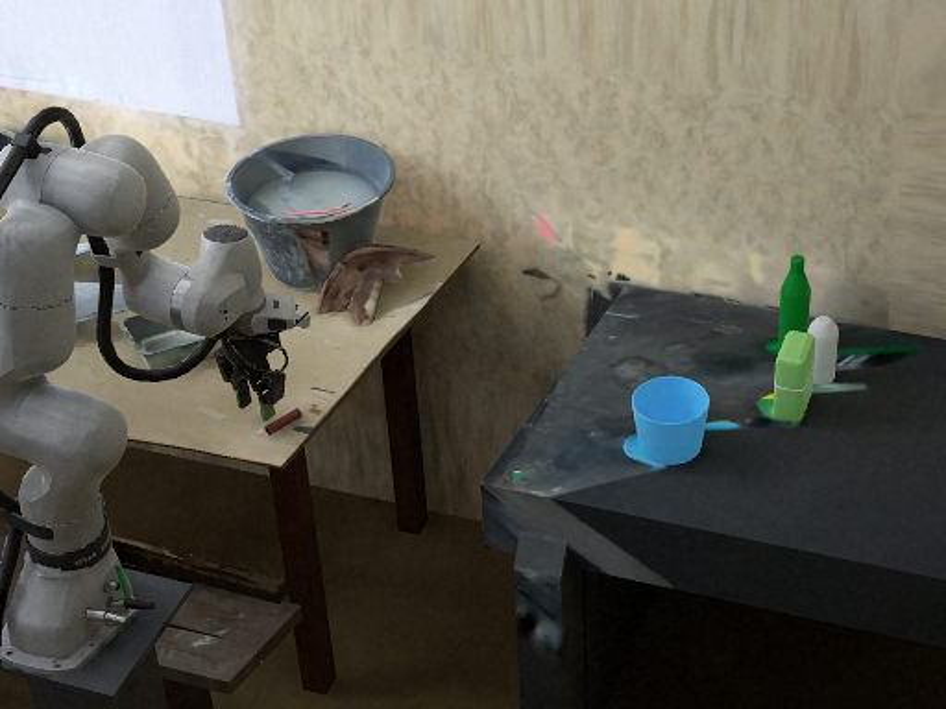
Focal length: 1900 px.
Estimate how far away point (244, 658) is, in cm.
307.7
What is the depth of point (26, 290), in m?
2.470
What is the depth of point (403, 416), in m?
3.747
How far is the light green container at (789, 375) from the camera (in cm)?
312.4
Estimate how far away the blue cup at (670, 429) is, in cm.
317.4
